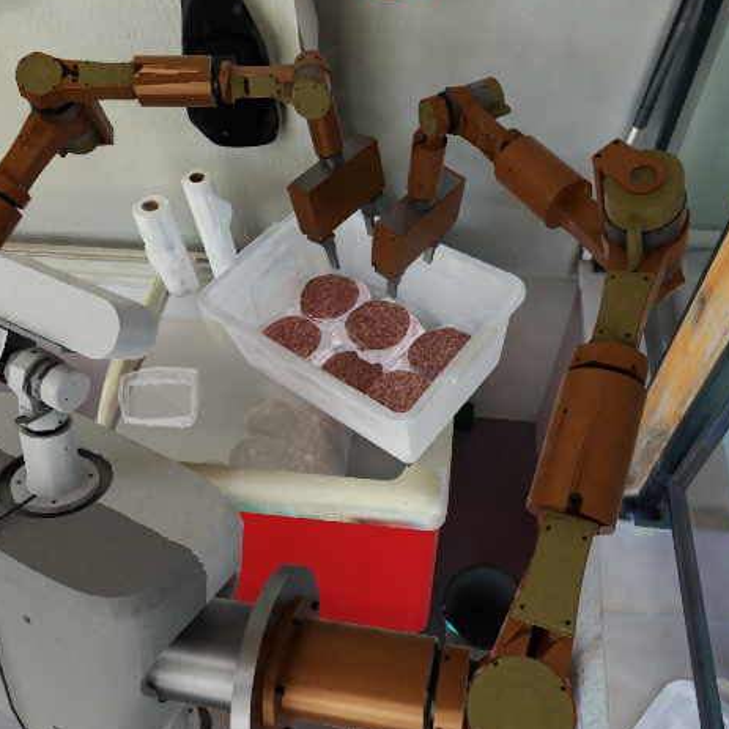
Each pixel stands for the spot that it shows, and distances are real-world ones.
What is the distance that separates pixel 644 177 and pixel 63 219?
136.5 centimetres

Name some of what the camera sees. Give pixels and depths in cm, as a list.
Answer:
- translucent plastic container [148, 386]: 127.3 cm
- tall white plastic bag roll [216, 235]: 130.9 cm
- short white plastic bag roll [148, 219]: 124.9 cm

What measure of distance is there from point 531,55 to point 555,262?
1.661 ft

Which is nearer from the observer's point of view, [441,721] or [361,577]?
[441,721]

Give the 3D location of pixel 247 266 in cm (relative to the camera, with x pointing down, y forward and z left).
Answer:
(-17.1, 120.4, 20.7)

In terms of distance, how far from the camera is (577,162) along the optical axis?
138.8 cm

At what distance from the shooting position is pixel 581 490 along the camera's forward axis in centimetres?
46.9

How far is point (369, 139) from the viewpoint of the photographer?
1.028 m

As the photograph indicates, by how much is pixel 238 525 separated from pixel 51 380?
0.625ft

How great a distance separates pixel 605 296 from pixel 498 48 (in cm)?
85.0

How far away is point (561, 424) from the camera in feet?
1.652

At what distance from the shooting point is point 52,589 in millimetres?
475

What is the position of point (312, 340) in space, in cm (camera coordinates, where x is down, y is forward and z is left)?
(-4.1, 123.6, 9.5)

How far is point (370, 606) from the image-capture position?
156.7cm

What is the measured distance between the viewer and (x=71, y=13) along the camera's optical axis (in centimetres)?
116.9

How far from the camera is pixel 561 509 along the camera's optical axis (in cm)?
47.4

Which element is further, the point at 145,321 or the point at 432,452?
the point at 432,452

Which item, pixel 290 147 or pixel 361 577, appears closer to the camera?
pixel 290 147
